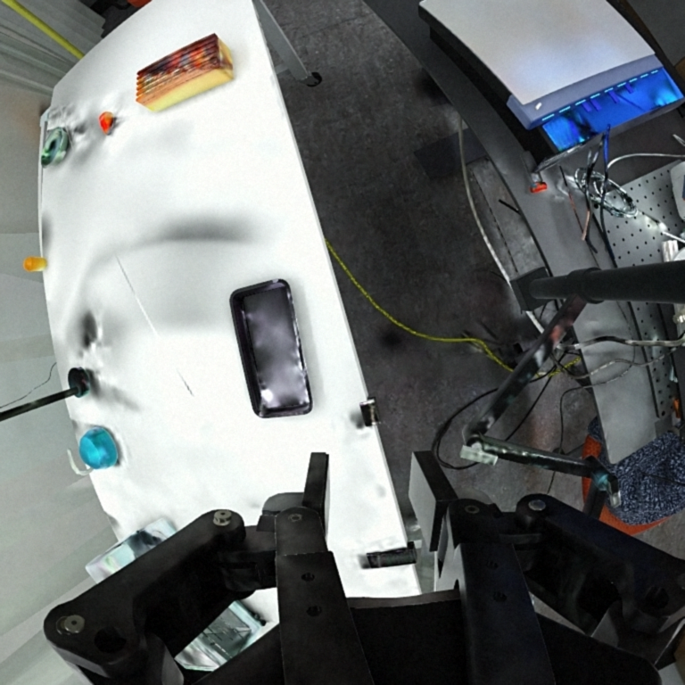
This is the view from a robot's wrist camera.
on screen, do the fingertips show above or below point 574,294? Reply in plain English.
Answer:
The fingertips appear below point 574,294 in the 2D image.
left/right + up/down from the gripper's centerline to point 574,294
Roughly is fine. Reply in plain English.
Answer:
26 cm right and 8 cm up to line up with point 574,294.
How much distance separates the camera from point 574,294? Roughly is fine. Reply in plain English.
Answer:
It's about 34 cm away.
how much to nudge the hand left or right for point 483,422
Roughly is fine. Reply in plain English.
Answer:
Maybe 15 cm right.
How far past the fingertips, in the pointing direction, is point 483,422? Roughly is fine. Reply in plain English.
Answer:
About 24 cm, forward only.
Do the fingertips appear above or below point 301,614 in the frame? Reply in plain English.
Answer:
In the frame, the fingertips are above point 301,614.
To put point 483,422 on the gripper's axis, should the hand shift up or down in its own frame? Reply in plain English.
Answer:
To aim directly at point 483,422, the end effector must shift, in its own frame, down.
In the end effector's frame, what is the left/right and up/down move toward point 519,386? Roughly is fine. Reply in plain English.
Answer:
The in-plane displacement from the gripper axis to point 519,386 amounts to 19 cm right and 3 cm down.
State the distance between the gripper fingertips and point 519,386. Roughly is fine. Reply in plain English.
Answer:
30 cm.
